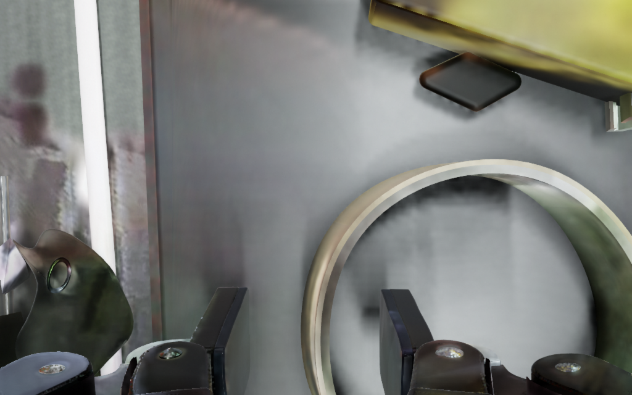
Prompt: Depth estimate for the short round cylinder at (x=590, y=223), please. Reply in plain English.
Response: Seen from the camera, the short round cylinder at (x=590, y=223) lies at a depth of 15.7 cm.

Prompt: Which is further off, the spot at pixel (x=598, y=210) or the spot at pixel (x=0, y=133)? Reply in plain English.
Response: Between the spot at pixel (x=598, y=210) and the spot at pixel (x=0, y=133), the greater distance from the camera belongs to the spot at pixel (x=0, y=133).

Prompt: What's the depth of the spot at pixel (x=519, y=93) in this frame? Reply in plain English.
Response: The spot at pixel (x=519, y=93) has a depth from the camera of 17.6 cm.

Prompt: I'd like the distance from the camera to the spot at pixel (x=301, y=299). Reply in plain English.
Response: Judging by eye, the spot at pixel (x=301, y=299) is 17.7 cm from the camera.

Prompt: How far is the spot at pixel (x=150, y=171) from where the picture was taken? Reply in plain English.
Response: The camera sees the spot at pixel (x=150, y=171) at a depth of 18.6 cm.

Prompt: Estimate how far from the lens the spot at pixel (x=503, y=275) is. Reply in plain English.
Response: The spot at pixel (x=503, y=275) is at a depth of 17.6 cm.

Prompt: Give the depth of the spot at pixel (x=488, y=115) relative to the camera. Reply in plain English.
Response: The spot at pixel (x=488, y=115) sits 17.6 cm from the camera.

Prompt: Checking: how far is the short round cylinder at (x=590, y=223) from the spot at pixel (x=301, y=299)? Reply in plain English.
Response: Between the short round cylinder at (x=590, y=223) and the spot at pixel (x=301, y=299), the distance is 7.5 cm.

